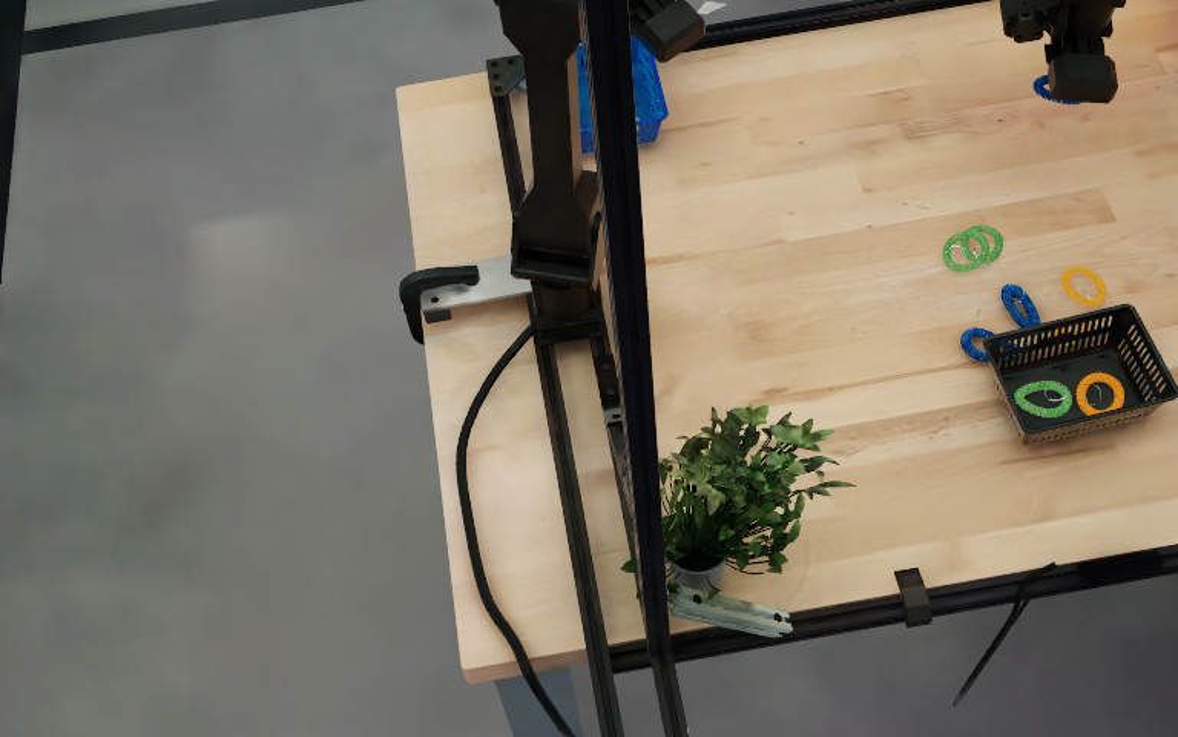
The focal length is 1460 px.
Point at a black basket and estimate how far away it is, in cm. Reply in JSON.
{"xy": [1063, 364], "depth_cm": 145.9}
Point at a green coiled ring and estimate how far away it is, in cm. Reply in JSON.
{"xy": [956, 237], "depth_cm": 153.9}
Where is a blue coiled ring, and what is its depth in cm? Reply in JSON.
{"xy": [1026, 306], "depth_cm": 149.3}
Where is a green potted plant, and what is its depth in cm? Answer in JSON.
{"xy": [721, 493], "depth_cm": 118.8}
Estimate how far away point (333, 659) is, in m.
2.247
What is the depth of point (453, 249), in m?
1.597
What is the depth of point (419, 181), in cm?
165.3
